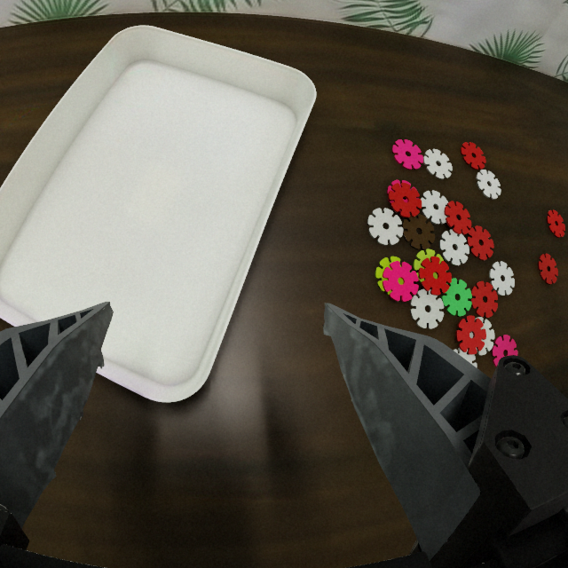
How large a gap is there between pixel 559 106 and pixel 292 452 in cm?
56.0

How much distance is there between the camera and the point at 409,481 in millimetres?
67

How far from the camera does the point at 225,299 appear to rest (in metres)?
0.261

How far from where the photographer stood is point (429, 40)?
0.387 m

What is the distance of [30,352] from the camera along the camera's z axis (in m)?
0.078

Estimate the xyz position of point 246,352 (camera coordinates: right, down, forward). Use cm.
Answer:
(-2.5, 4.7, 26.1)

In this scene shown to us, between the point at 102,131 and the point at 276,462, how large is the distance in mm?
285

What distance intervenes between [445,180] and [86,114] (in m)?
0.323

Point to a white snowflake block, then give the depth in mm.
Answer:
(423, 317), 292 mm

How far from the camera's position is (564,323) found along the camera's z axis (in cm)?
32.7

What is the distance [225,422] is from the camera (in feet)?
0.810

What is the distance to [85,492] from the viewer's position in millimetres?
215

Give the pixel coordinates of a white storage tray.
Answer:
(161, 238)

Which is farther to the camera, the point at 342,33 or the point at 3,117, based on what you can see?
the point at 342,33

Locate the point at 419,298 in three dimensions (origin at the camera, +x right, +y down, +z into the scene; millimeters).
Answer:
(107, 13, 294)

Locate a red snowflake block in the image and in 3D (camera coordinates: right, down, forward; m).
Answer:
(473,326), at (0.158, 0.039, 0.297)

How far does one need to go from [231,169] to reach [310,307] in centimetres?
12.0

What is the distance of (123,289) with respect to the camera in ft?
0.818

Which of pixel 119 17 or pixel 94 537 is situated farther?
pixel 119 17

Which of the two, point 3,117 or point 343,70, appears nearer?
point 3,117
